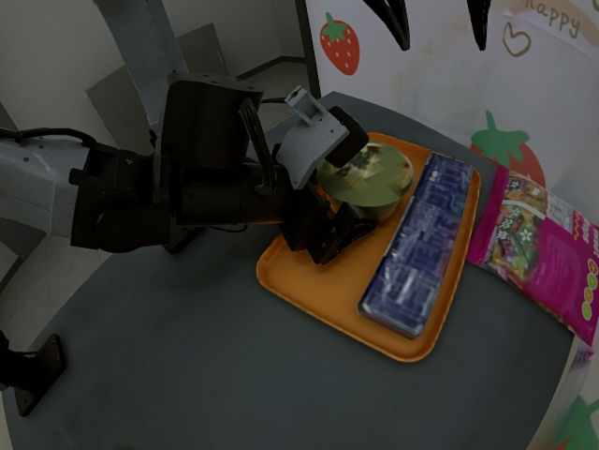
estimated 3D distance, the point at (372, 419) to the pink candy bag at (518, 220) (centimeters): 28.9
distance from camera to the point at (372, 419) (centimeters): 19.0
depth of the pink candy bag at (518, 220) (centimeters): 25.0
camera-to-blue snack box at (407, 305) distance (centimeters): 22.4
